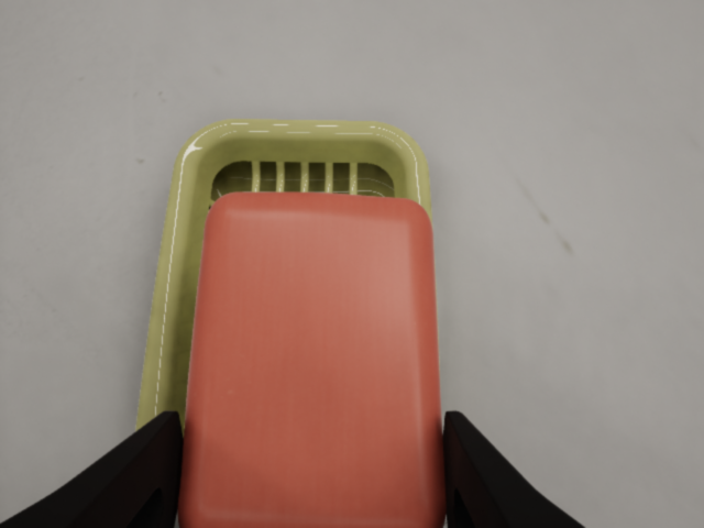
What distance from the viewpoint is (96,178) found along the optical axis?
22.5 centimetres

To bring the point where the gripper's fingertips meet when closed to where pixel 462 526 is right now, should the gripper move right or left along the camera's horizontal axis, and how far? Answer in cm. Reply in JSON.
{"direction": "right", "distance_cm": 2.8}

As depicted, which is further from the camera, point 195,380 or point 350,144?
point 350,144

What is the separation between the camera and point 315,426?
0.369 feet

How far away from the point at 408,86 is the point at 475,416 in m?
0.138

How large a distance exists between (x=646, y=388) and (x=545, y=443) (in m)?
0.041

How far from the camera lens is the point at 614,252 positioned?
0.217 meters

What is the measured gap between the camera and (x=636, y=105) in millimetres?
243

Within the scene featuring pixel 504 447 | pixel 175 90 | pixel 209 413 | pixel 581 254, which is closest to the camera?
pixel 209 413

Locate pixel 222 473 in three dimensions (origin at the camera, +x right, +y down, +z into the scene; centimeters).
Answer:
(-2.4, 4.0, 10.9)

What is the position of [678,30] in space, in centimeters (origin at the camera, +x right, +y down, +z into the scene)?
(14.7, -10.5, 26.0)

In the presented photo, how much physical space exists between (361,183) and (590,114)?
0.336ft

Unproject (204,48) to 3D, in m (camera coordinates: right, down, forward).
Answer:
(-0.064, -0.094, 0.251)

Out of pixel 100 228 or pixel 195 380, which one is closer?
pixel 195 380

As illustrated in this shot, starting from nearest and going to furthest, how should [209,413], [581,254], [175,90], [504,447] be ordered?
[209,413], [504,447], [581,254], [175,90]

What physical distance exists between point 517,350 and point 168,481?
0.132 m

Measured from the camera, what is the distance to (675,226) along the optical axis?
0.222 meters

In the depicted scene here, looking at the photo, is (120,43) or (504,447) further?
(120,43)

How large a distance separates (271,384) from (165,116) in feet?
0.527

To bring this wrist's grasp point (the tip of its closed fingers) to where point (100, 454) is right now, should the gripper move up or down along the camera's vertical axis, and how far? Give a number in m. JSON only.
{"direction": "down", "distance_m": 0.027}

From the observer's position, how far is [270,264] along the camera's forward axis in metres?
0.124

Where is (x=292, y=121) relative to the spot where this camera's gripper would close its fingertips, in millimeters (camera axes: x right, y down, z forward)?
(-12, -84, 79)

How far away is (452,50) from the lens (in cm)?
25.3

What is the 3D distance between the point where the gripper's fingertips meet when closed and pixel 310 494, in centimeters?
1.3

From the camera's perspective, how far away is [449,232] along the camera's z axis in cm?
21.9

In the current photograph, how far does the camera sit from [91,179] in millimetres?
225

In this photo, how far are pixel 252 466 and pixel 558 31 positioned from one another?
234 mm
